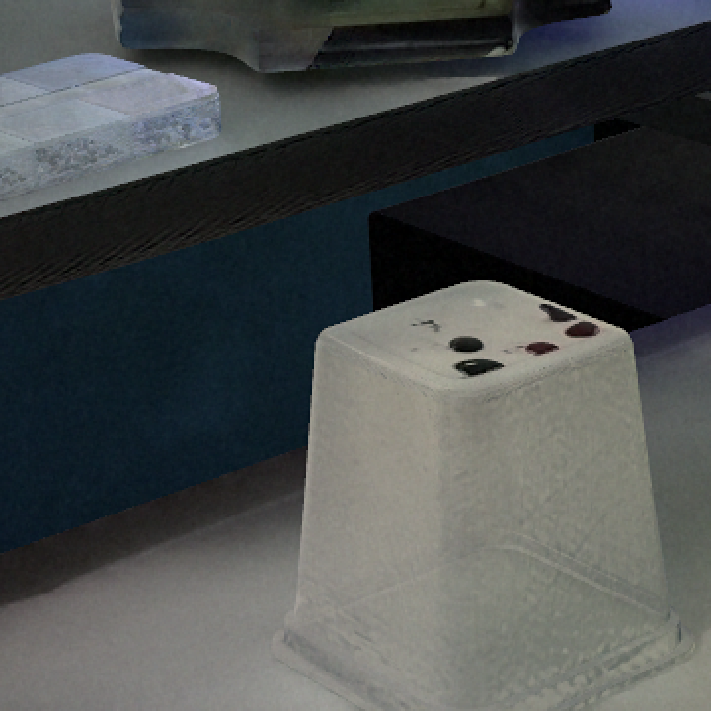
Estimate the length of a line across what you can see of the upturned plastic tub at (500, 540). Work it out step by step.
Real span: about 7.6 cm
Edges: (304, 495), (653, 495)
Span in pixels = 653 - 304 = 349 px
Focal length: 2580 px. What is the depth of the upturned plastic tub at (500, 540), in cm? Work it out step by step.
Depth = focal length * real span / span in pixels = 2580 * 7.6 / 349 = 56.2 cm
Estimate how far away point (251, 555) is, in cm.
62.1
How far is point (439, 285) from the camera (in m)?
0.968
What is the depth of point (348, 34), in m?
0.634
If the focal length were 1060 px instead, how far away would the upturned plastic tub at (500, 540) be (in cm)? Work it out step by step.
Depth = focal length * real span / span in pixels = 1060 * 7.6 / 349 = 23.1 cm
